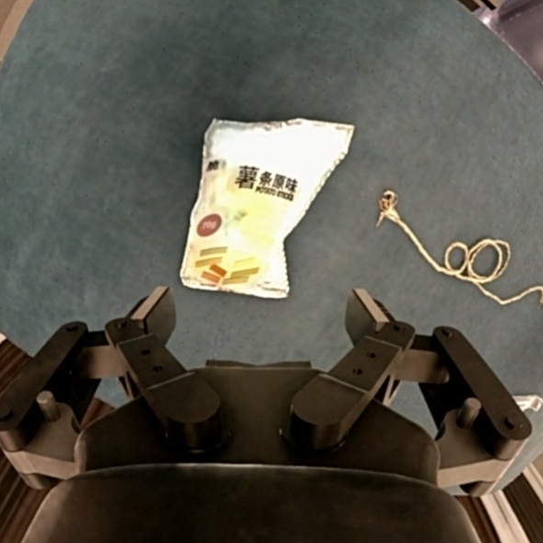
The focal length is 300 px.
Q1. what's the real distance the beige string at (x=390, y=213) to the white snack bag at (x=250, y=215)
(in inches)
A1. Around 6 inches.

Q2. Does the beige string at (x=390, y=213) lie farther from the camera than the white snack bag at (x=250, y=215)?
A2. Yes.

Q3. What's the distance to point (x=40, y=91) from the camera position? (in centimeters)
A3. That's 24 centimeters.

